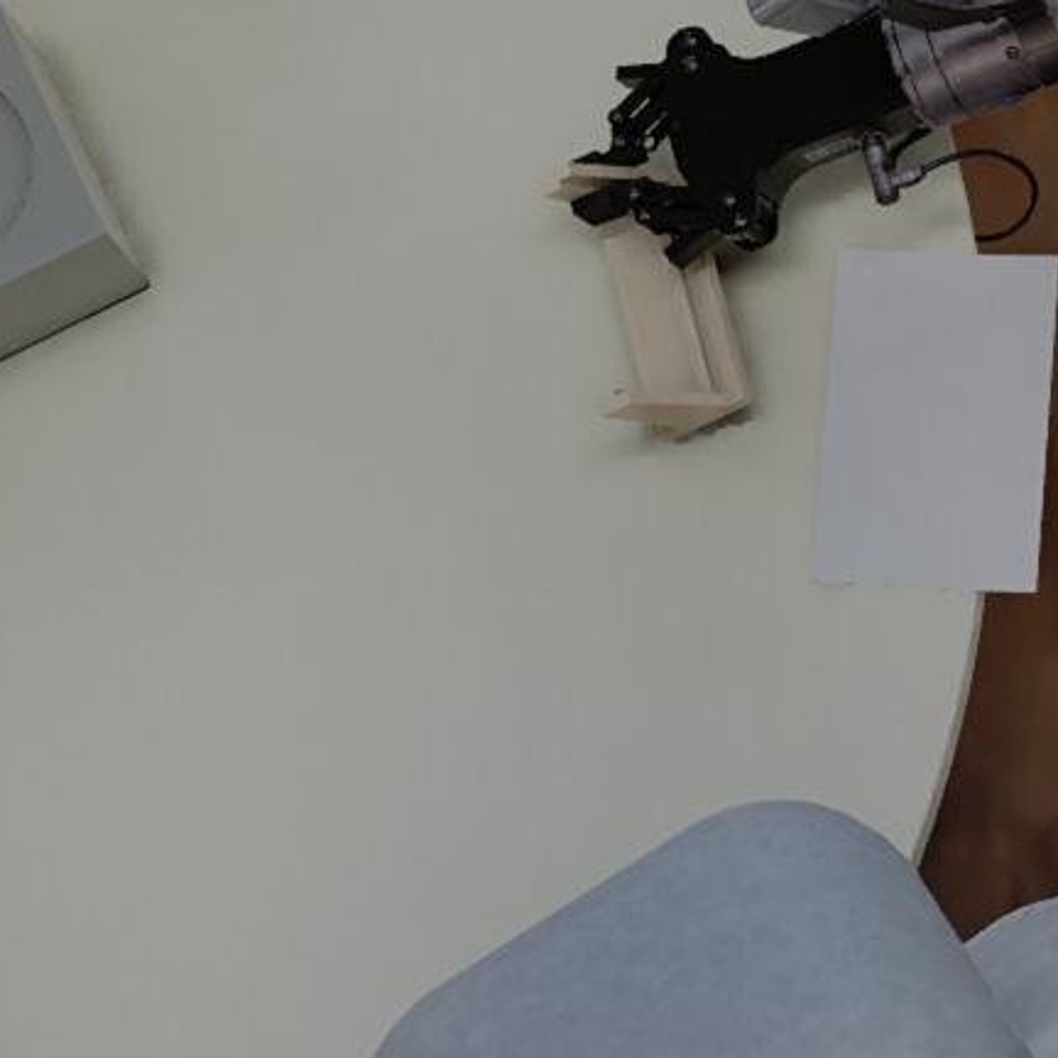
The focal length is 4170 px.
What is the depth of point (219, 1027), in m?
1.636
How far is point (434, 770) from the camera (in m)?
1.653
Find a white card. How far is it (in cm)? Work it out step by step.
Location: (949, 510)
Edges: (923, 587), (947, 254)
Span in the image = sqrt((947 - 923)**2 + (587 - 254)**2) = 334 px
True span ~ 13.9 cm
Depth = focal length * true span / span in the image = 4170 * 13.9 / 334 = 173.5 cm
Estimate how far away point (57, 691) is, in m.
1.682
